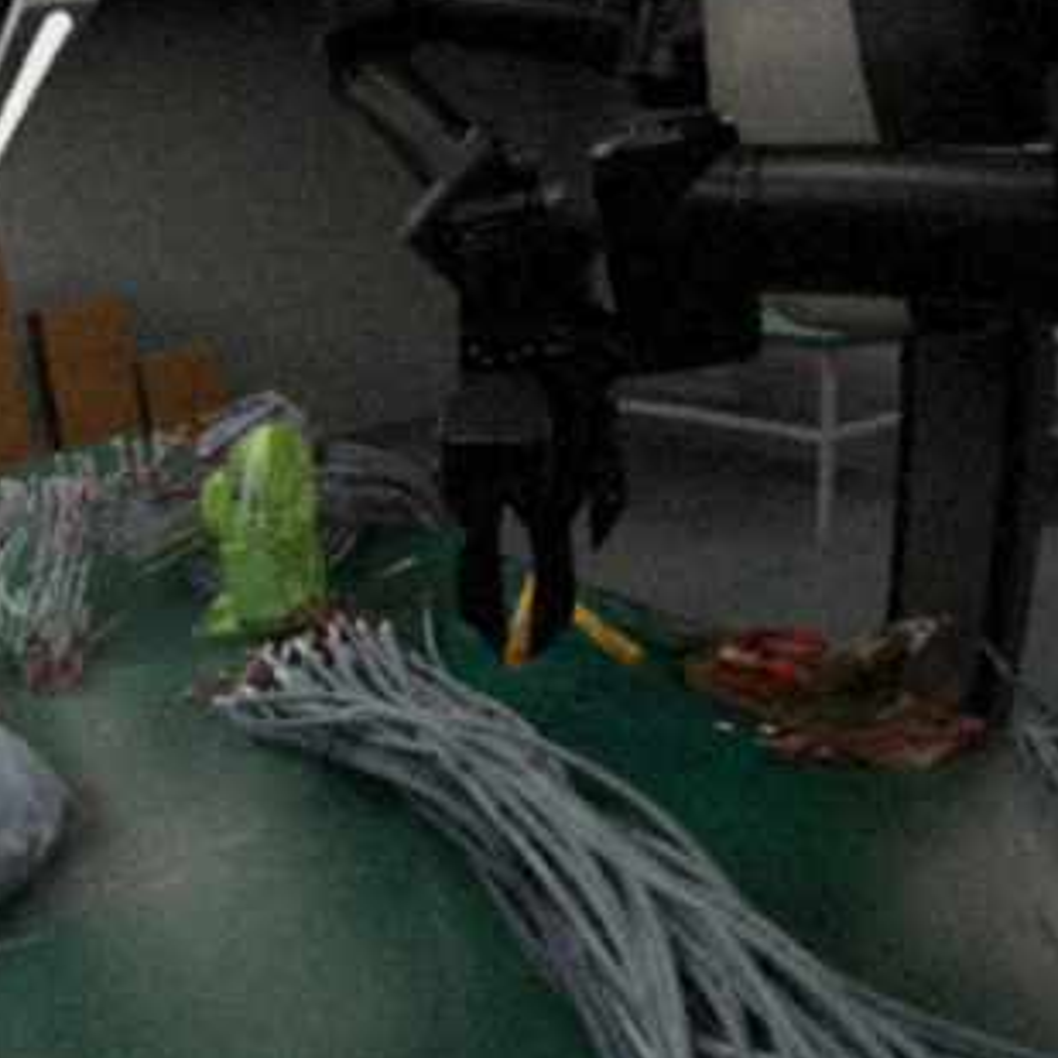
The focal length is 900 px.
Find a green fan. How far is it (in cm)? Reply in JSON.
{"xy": [251, 487], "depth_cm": 70.5}
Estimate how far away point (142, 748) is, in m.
0.62
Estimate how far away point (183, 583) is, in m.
0.94
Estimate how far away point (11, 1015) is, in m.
0.38
